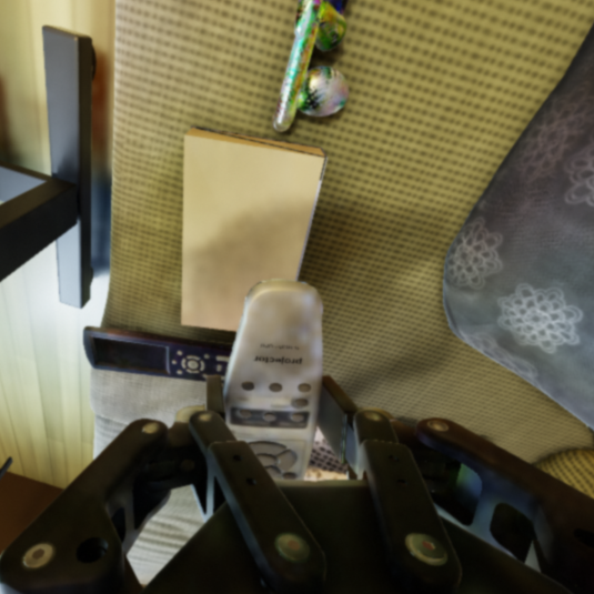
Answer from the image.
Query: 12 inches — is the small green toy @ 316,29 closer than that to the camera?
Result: Yes
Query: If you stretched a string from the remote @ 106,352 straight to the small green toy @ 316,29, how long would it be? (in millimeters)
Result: 345 millimeters
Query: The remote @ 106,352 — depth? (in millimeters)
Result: 361 millimeters
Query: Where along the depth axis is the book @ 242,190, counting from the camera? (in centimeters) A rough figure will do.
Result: 28 centimeters
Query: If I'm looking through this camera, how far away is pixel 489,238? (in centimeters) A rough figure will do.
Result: 32 centimeters
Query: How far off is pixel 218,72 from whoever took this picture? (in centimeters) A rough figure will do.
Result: 26 centimeters
